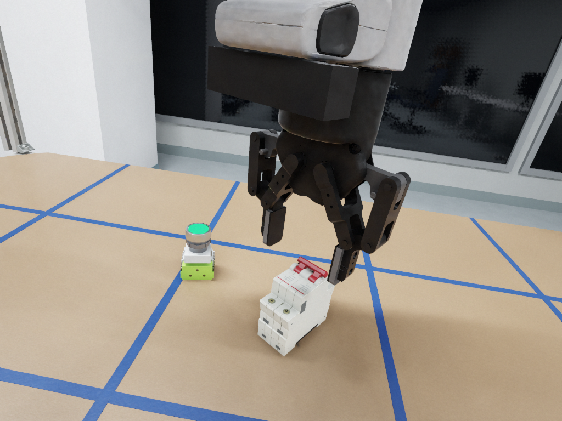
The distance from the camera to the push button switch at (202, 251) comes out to 38.4 centimetres.
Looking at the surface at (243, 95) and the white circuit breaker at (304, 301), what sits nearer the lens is the surface at (243, 95).
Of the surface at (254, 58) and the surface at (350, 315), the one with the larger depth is the surface at (350, 315).
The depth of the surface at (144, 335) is 31.4 centimetres.
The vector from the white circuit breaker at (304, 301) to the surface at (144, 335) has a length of 15.8 centimetres.
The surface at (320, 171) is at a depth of 23.9 centimetres.
